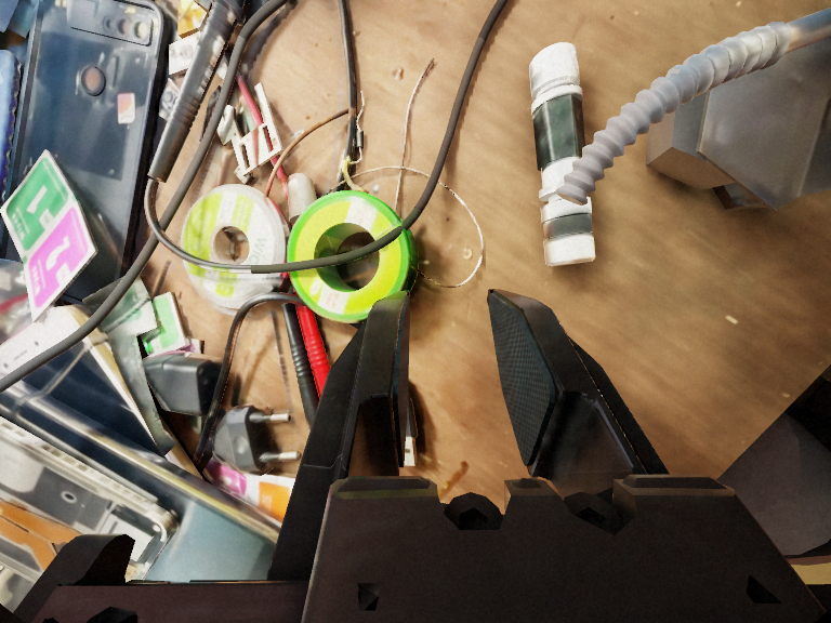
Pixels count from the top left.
**Question:** The gripper tips — how far from the green solder wire spool @ (326, 286) in inches? Digits only.
**Answer:** 1.9

**Question:** In the direction the gripper is pointing, how far off is the clear braid spool @ (239, 206) in inches? Digits only.
**Answer:** 1.9

**Question:** Tell me which way, left or right, the TCP should go for the clear braid spool @ (239, 206).
**Answer:** left

**Question:** Is the long black cable @ (265, 12) left or right of the robot hand?
**Answer:** left

**Question:** distance left right from fingers to the surface at (263, 120) in inches? Digits only. Positive means left.
**Answer:** 3.0

**Question:** Tell the distance of the fingers tips to the surface at (279, 306). Give it in inches. Digits only.
**Answer:** 3.4

